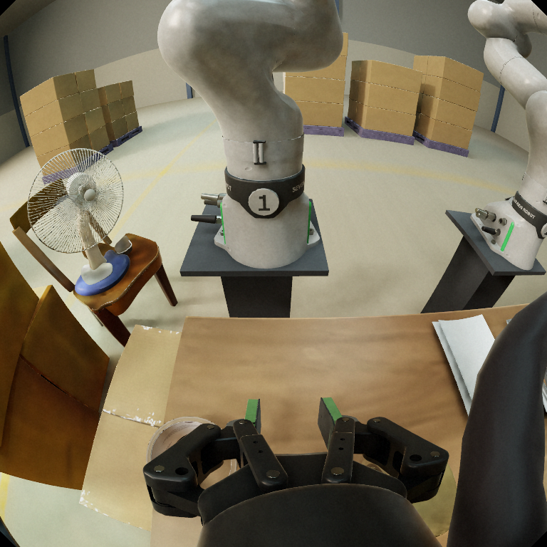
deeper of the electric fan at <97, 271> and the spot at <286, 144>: electric fan at <97, 271>
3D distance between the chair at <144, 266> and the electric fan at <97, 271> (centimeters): 20.2
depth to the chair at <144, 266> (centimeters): 92.8
